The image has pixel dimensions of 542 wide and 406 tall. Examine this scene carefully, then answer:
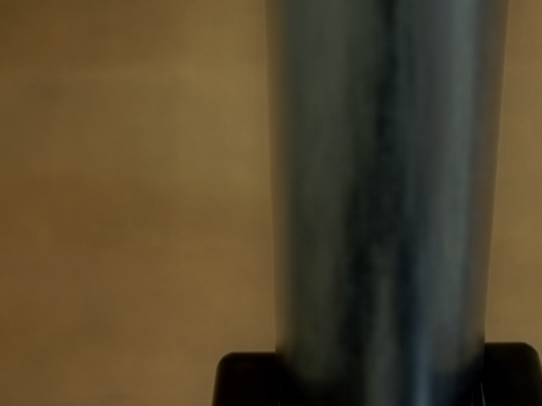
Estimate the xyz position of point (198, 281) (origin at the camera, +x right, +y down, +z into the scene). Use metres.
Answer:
(-0.010, 0.011, 0.155)

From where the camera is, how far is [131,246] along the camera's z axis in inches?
6.02

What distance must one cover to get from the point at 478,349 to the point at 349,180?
23mm

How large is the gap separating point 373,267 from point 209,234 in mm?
60

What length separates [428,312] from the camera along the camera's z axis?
9.6 cm

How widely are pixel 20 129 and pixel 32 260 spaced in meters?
0.020

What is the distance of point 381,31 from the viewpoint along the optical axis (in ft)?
0.280

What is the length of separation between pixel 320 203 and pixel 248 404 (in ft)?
0.075

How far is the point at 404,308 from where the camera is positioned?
9.5 cm

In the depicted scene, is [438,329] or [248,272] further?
[248,272]

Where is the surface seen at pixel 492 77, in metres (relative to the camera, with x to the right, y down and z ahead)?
(0.018, -0.010, 0.091)

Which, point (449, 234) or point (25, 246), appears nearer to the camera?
point (449, 234)

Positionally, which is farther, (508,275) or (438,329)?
(508,275)

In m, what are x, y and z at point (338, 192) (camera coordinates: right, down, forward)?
(0.006, -0.001, 0.092)

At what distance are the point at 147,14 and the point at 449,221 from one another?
5.7cm

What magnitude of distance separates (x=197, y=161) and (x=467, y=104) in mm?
62

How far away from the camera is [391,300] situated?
9.5 cm

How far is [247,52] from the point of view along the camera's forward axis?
13.8 centimetres

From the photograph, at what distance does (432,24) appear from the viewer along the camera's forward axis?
0.280 feet

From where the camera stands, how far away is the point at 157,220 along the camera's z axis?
0.151 m

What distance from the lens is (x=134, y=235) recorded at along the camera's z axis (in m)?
0.152
